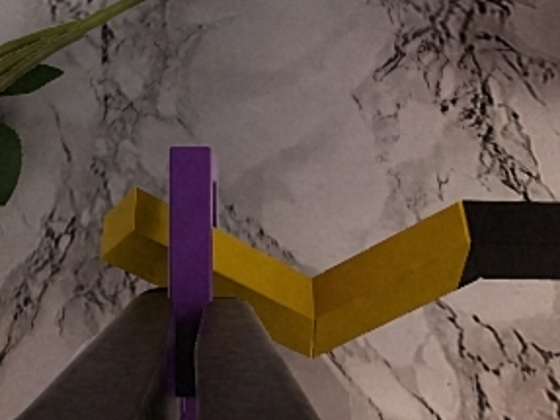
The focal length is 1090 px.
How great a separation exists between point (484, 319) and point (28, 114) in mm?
185

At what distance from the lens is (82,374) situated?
8.0 cm

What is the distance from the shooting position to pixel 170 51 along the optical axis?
43.8 cm

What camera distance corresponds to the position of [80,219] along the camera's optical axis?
1.233 feet

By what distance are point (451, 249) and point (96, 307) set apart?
0.254 m

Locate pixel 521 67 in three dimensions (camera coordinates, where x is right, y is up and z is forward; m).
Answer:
(0.096, 0.057, 0.438)

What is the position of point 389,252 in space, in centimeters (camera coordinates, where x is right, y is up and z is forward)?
(1.1, -0.4, 11.5)

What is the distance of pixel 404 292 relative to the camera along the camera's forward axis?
11.4cm

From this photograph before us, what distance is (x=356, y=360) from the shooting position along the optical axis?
13.41 inches

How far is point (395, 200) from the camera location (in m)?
0.387

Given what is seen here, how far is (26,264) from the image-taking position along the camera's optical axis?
1.186ft

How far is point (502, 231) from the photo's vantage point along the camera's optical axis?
11.0cm

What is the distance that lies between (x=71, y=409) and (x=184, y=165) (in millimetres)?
33

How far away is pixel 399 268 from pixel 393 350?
235mm

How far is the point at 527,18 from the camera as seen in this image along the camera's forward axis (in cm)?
45.9

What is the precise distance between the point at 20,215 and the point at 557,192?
0.189 m

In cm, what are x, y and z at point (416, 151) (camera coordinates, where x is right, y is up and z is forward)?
(5.0, 2.2, 40.4)

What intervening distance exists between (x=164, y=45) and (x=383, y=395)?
18.1cm
